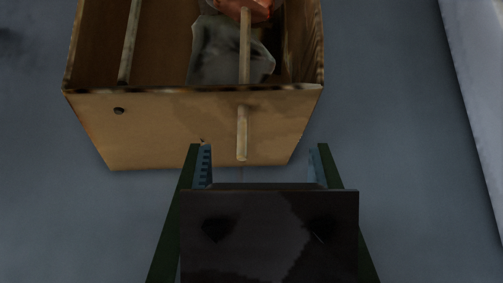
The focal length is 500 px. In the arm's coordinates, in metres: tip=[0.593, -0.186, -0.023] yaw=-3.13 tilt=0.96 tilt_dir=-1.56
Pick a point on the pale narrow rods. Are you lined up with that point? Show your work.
Pale narrow rods: at (123, 71)
Spot straight below the gripper: (255, 232)
Offset right in the image: about -0.057 m
Offset up in the image: about 0.052 m
Image right, in the arm's axes = (cos(yaw), sin(yaw)) = (cos(-3.13), sin(-3.13)) = (-1.000, -0.012)
Image up, in the arm's axes = (-sin(yaw), cos(yaw)) = (0.012, -1.000)
Move = offset right * image right + offset up * image up = -0.057 * (-1.000, -0.012) + 0.052 * (0.012, -1.000) = (0.058, -0.051) m
New position = tip + move = (0.593, -0.186) + (0.058, -0.051) = (0.651, -0.237) m
Distance to move = sqrt(0.058^2 + (-0.051)^2) = 0.077 m
Lined up (within 0.02 m)? 0.077 >= 0.02, so no
